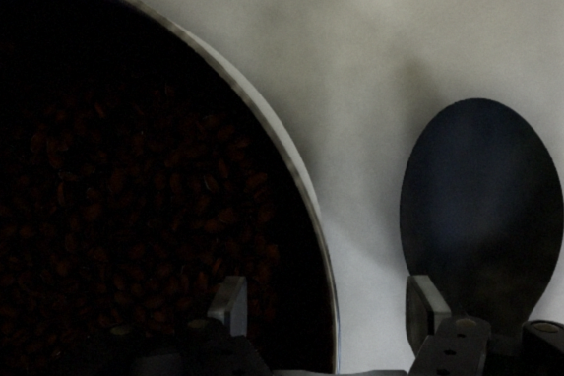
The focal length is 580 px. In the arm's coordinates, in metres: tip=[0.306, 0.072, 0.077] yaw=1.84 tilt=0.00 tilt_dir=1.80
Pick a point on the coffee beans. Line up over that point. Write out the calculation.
Coffee beans: pixel (183, 108)
Going straight down, the gripper lands at: (325, 277)
Gap right in the image ~ -0.064 m
Gap up in the image ~ 0.062 m
Image right, in the arm's axes = (cos(yaw), sin(yaw)) = (cos(1.84), sin(1.84)) = (-0.266, 0.964)
Image up, in the arm's axes = (-sin(yaw), cos(yaw)) = (-0.964, -0.266)
Move = gap right * image right + gap up * image up = -0.064 * (-0.266, 0.964) + 0.062 * (-0.964, -0.266) = (-0.043, -0.078) m
Goal = tip + move = (0.306, 0.072) + (-0.043, -0.078) = (0.263, -0.006) m
Distance to move = sqrt((-0.043)**2 + (-0.078)**2) = 0.089 m
Lined up to begin with (within 0.02 m)? 0.089 >= 0.02, so no
